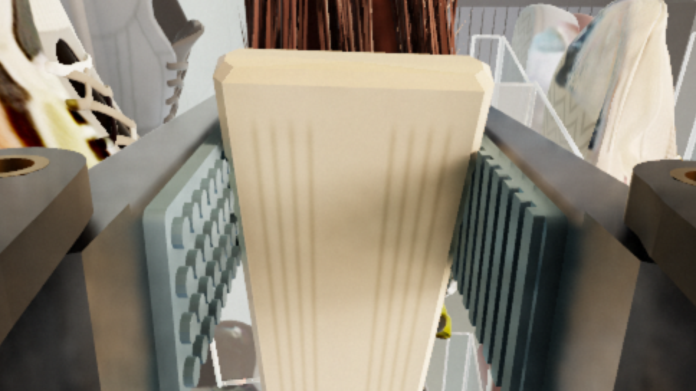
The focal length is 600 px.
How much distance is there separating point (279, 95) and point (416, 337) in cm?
5.4

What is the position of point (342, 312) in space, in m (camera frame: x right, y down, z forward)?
(-0.001, 0.020, 0.101)

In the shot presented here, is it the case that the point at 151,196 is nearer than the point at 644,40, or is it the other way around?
the point at 151,196

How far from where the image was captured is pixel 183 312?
6.1 centimetres

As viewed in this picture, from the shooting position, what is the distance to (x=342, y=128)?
74mm

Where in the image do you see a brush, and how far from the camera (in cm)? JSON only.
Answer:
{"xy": [380, 207], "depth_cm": 8.4}

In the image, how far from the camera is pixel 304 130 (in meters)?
0.07

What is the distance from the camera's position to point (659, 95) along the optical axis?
27.6 centimetres

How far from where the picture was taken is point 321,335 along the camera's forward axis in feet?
0.35

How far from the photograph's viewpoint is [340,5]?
83 millimetres

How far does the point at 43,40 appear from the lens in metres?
0.31

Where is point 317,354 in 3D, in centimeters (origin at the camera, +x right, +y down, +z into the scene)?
(-0.6, 2.9, 11.0)

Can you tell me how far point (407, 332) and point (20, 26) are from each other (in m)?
0.28

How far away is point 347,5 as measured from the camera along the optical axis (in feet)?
0.28

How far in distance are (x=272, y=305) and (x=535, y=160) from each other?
51 millimetres

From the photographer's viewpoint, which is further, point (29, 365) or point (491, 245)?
point (491, 245)

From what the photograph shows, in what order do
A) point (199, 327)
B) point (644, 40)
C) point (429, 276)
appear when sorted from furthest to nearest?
1. point (644, 40)
2. point (429, 276)
3. point (199, 327)

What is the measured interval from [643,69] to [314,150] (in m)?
0.24
